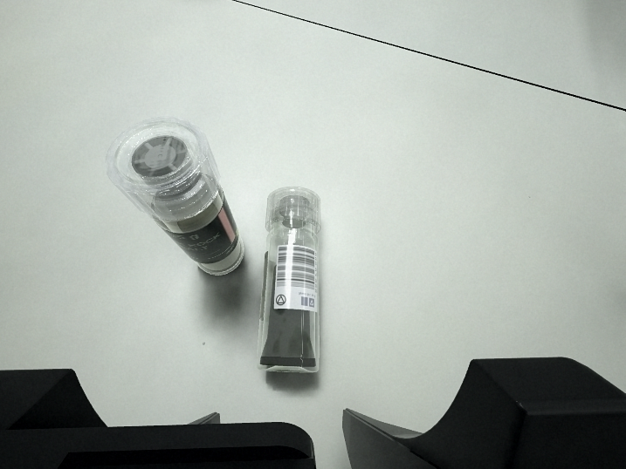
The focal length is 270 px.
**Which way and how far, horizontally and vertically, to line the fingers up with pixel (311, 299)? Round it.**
right 0.02 m; up 0.03 m

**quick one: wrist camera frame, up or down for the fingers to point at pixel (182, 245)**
up

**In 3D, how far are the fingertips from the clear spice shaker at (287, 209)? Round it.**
0.13 m

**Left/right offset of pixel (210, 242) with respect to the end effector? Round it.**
left 0.05 m

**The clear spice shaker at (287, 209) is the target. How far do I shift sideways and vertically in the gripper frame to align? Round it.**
right 0.01 m; up 0.08 m

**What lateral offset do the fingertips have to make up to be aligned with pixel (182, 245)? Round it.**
left 0.06 m

